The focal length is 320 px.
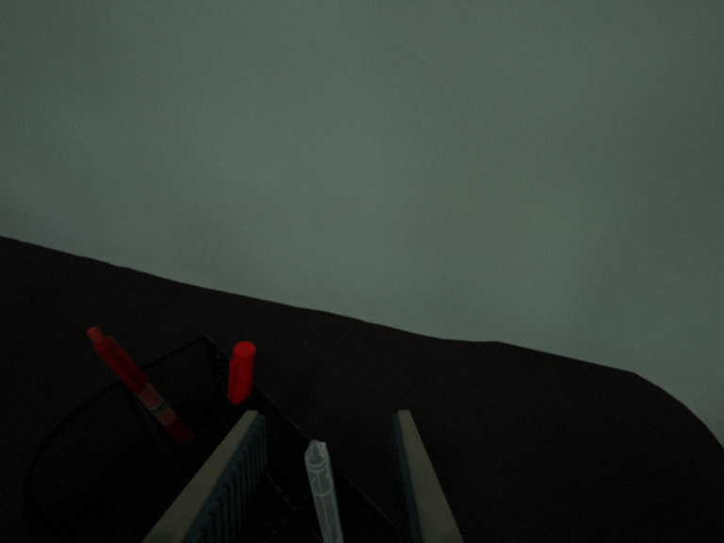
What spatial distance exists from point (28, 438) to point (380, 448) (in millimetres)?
304

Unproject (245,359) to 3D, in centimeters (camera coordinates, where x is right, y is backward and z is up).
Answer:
(-6.9, -19.0, -5.2)

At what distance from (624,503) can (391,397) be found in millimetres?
207

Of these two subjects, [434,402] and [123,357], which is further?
[434,402]

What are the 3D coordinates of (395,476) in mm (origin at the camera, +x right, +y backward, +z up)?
(10, -98, -62)

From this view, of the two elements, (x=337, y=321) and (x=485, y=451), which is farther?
(x=337, y=321)

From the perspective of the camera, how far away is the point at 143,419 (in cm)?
19.7

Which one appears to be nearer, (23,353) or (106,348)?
(106,348)

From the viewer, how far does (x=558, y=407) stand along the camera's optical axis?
338 mm

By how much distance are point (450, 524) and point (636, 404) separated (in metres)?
0.399

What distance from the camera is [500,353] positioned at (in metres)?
0.397

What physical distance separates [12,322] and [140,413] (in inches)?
13.41

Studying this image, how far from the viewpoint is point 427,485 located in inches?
3.25

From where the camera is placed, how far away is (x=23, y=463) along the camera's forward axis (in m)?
0.263

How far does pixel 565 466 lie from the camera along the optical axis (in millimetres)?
288

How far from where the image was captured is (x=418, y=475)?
0.086 metres

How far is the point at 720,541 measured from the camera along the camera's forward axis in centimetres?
24.8
